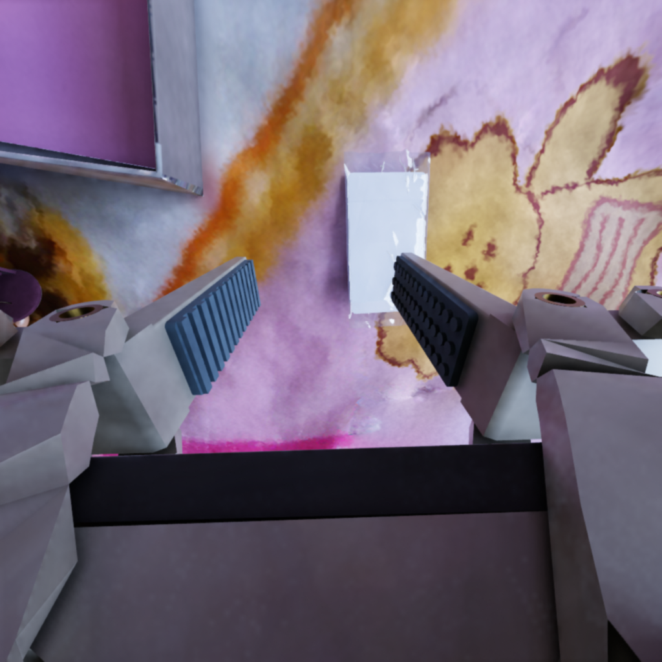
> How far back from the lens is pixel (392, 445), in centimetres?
21.3 cm
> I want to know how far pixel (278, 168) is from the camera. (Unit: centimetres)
11.8 cm
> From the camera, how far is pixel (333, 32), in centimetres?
10.0 cm
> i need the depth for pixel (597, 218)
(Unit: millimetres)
145 mm
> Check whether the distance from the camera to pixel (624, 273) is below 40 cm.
yes
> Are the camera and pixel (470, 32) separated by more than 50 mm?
yes
